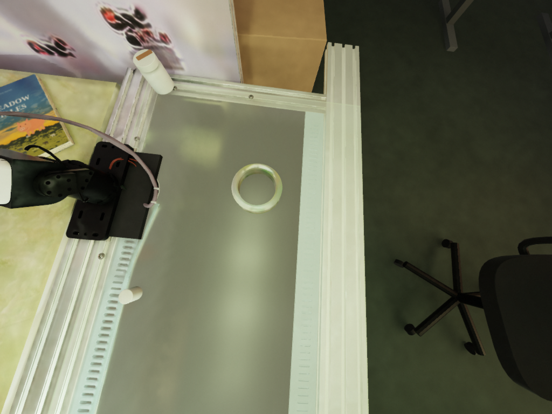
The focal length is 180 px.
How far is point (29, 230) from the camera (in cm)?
35.4
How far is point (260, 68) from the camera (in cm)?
60.5
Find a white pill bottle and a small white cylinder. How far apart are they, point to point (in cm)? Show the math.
White pill bottle: at (159, 86), depth ≈ 41.2 cm
Small white cylinder: at (130, 294), depth ≈ 31.5 cm
Gap in the image plane ≈ 42.3 cm
Depth gap = 41.2 - 31.5 = 9.7 cm
Straight-line distance = sqrt(gap in the image plane^2 + depth gap^2) = sqrt(42.3^2 + 9.7^2) = 43.4 cm
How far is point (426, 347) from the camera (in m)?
1.061
